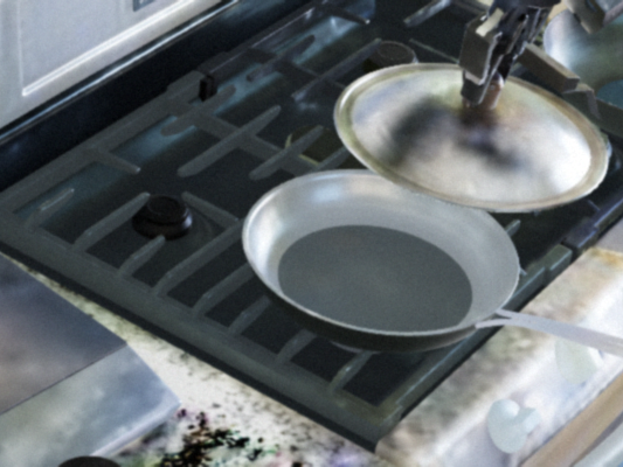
How far is it from the burner cap at pixel (152, 211) over to the pan lid at pixel (541, 139)?
roughly 0.41 m
What's the distance to the burner cap at pixel (152, 211) from the camera position?
roughly 2.12 m
What's the distance between the frying pan at pixel (433, 271) and the stove knob at pixel (516, 418)?
roughly 0.19 m
Need depth of the black stovetop at pixel (248, 48) from the camera.
roughly 2.37 m
Distance of the surface at (303, 22) relative to the surface at (590, 189)?
roughly 0.60 m
Depth estimate for the stove knob at pixel (516, 418), please.
roughly 1.92 m
Say the depth of the surface at (507, 200).
roughly 1.94 m
